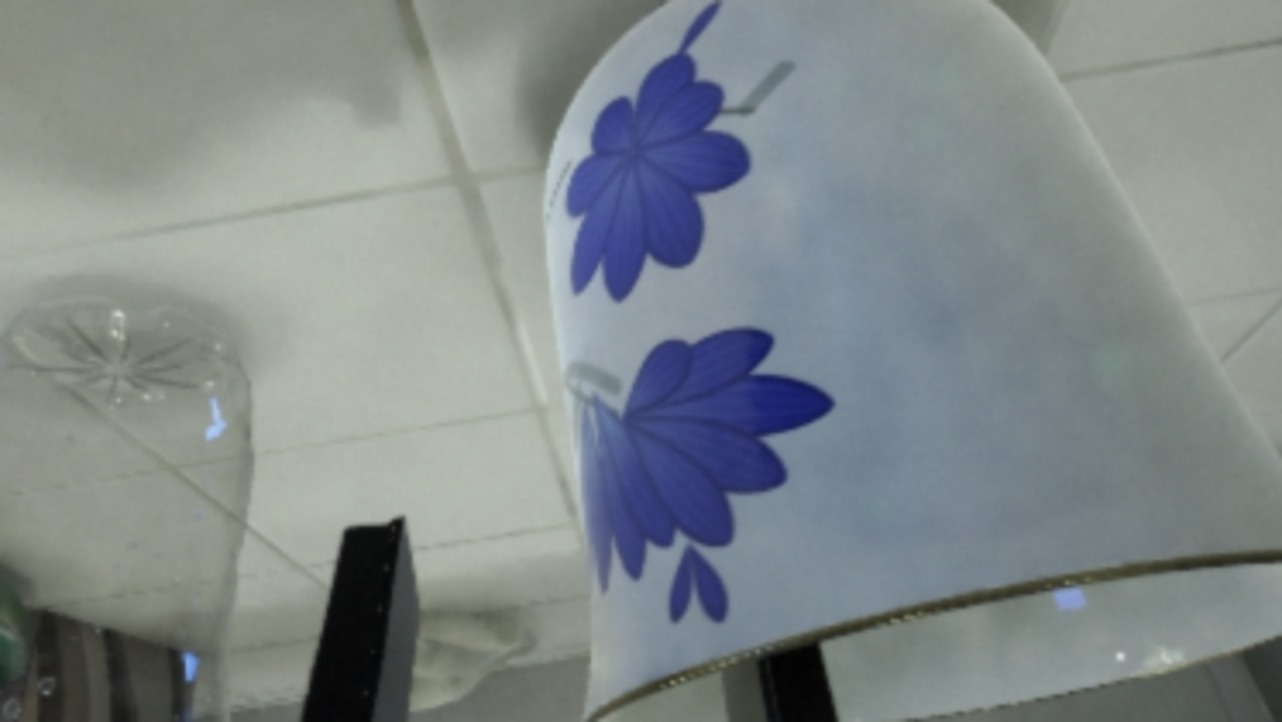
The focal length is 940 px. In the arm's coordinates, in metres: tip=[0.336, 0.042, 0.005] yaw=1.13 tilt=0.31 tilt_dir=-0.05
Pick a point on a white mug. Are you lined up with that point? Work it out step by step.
White mug: at (805, 204)
Spot straight below the gripper: (506, 76)
Error right in the picture ≈ 0.031 m
Error up in the picture ≈ 0.033 m (as if seen from straight overhead; perspective puts the point's pixel below the landing spot)
Picture right, in the arm's axes = (cos(yaw), sin(yaw)) = (cos(1.13), sin(1.13)) = (0.427, 0.904)
Picture up, in the arm's axes = (-sin(yaw), cos(yaw)) = (-0.904, 0.427)
Move = error right × picture right + error up × picture up = 0.031 × (0.427, 0.904) + 0.033 × (-0.904, 0.427) = (-0.017, 0.042) m
New position = tip + move = (0.336, 0.042) + (-0.017, 0.042) = (0.319, 0.084) m
Length of the move = √((-0.017)² + 0.042²) = 0.045 m
Lined up (within 0.02 m)? 0.045 ≥ 0.02, so no
